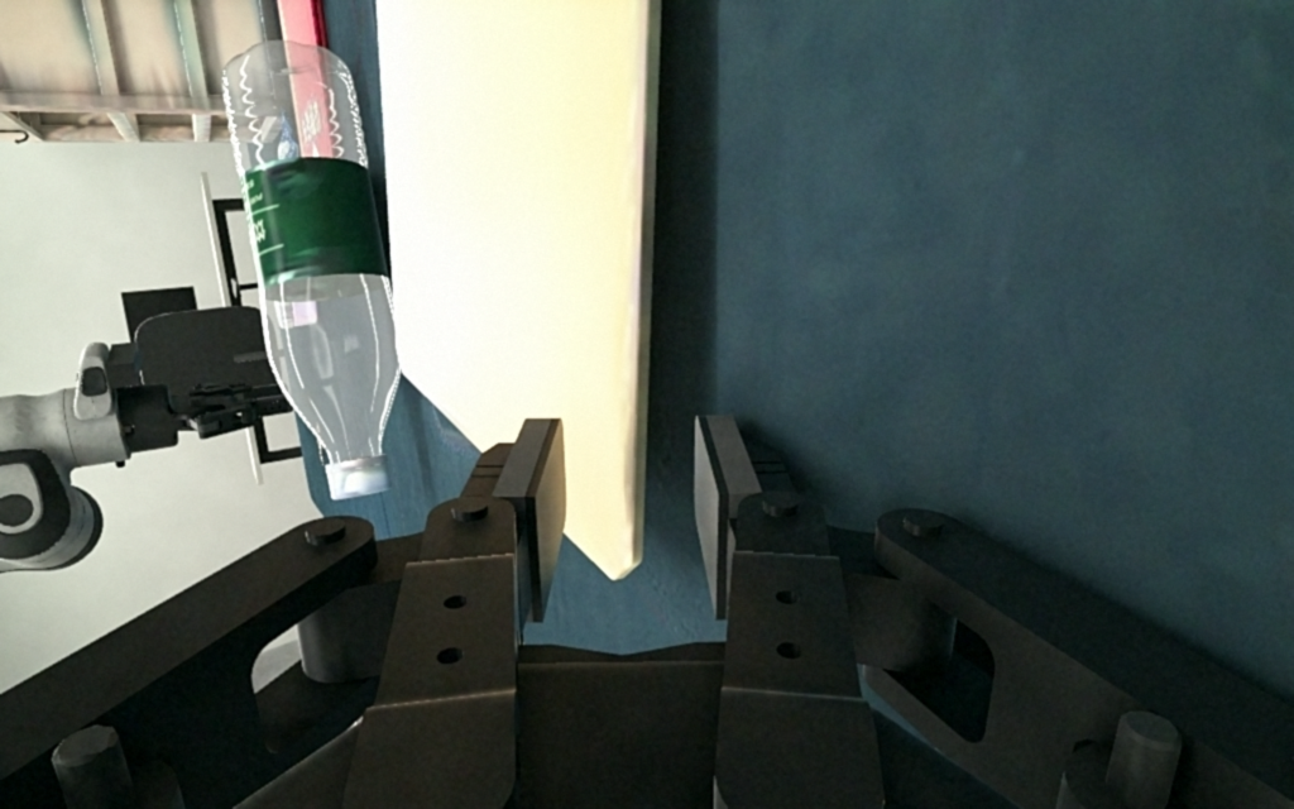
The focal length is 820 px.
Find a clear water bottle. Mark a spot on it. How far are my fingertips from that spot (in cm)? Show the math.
Where the fingertips would meet: at (629, 477), depth ≈ 15.4 cm
Clear water bottle: at (283, 124), depth ≈ 39.2 cm
Forward = object depth − fingertip depth = 39.2 − 15.4 = 23.8 cm
Right of the fingertips ≈ -17.1 cm
Down from the fingertips ≈ -14.8 cm
Total distance = √(forward² + right² + down²) = √(23.8² + (-17.1)² + (-14.8)²) = 32.8 cm
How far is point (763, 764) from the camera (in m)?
0.060
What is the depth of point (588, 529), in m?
0.188
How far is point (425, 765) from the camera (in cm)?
6.0
